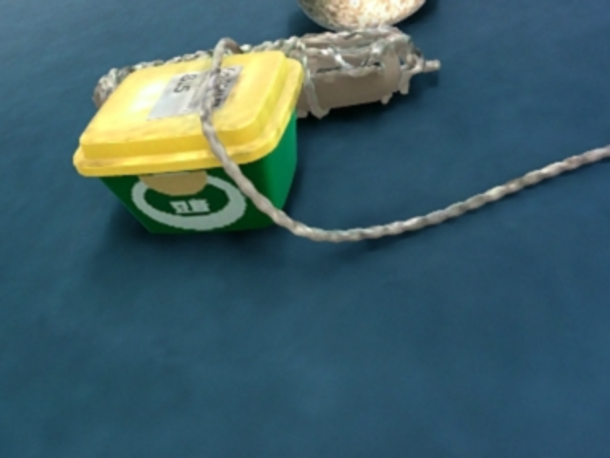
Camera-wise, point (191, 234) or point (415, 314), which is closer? Point (415, 314)
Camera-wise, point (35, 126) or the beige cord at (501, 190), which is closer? The beige cord at (501, 190)
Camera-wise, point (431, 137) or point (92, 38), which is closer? Point (431, 137)
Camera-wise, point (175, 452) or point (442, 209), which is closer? Point (175, 452)
